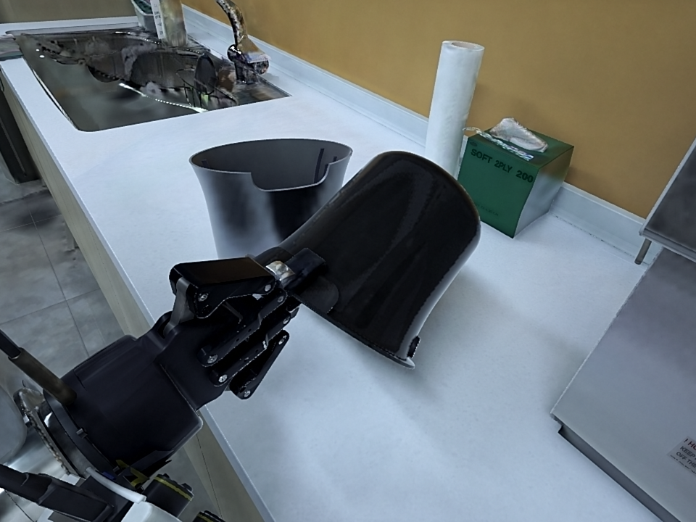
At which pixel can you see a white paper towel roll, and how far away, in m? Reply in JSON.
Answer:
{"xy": [442, 143], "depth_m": 0.702}

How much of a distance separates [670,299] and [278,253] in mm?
268

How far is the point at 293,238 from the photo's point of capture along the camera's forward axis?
353 millimetres

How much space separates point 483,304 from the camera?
52.5 centimetres

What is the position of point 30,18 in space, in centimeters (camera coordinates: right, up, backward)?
(-101.6, 77.5, -138.0)

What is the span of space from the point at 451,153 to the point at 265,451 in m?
0.542

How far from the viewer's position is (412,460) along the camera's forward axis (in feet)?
1.213

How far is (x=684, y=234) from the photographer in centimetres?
17.9

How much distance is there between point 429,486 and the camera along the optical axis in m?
0.354

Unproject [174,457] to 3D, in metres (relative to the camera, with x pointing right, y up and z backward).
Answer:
(-0.484, -0.549, -1.199)

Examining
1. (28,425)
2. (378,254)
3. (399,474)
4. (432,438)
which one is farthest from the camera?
(432,438)

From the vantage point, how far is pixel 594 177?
2.146 feet

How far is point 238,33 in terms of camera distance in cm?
105.8

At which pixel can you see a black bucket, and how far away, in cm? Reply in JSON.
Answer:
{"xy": [410, 227], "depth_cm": 33.4}

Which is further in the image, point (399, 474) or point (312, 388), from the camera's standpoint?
point (312, 388)

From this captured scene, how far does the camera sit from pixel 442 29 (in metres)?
0.768

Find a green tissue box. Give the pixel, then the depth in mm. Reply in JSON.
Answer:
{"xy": [504, 195], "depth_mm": 615}

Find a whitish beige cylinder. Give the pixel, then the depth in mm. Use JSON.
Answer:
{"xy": [172, 22], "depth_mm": 1303}

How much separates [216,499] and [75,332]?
0.977 m

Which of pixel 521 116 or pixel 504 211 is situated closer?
pixel 504 211

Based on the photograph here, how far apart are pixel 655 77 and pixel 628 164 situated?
0.116 metres
